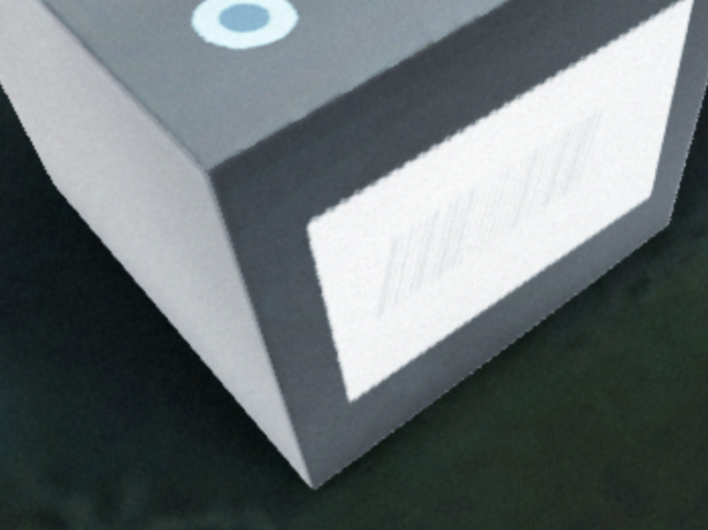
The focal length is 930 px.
further back: the dark grey box at x=367, y=227 or the point at x=114, y=369 = The point at x=114, y=369.
further back: the point at x=468, y=253 or the point at x=526, y=393 = The point at x=526, y=393.
further back: the point at x=272, y=7 or the point at x=164, y=255 = The point at x=164, y=255.
further back: the point at x=292, y=369 or the point at x=23, y=444 = The point at x=23, y=444.
distance from the point at x=272, y=7 to the dark grey box at x=367, y=227 = 3.2 centimetres.
the point at x=23, y=444–the point at x=164, y=255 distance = 5.6 centimetres.
dist the point at x=526, y=393 to the point at x=468, y=253 = 4.2 centimetres.
